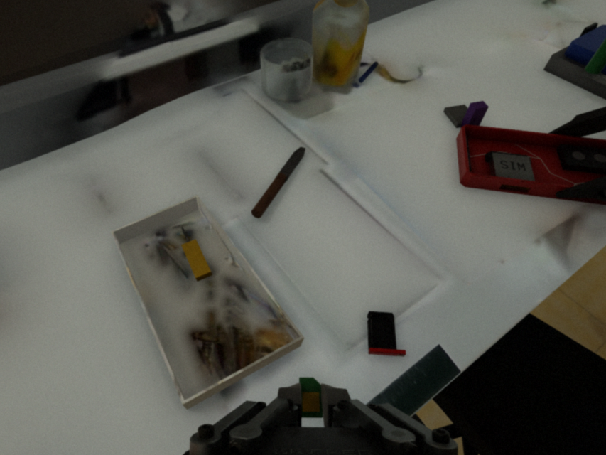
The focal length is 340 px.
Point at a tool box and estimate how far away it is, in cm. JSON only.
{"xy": [215, 355], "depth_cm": 25.7}
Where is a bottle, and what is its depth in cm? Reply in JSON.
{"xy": [339, 44], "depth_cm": 39.4}
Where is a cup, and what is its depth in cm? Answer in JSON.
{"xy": [287, 84], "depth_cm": 41.5}
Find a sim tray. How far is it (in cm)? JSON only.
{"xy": [376, 337], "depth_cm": 26.4}
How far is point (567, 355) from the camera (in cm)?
61.1
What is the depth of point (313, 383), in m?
0.224
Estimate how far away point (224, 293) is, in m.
0.284
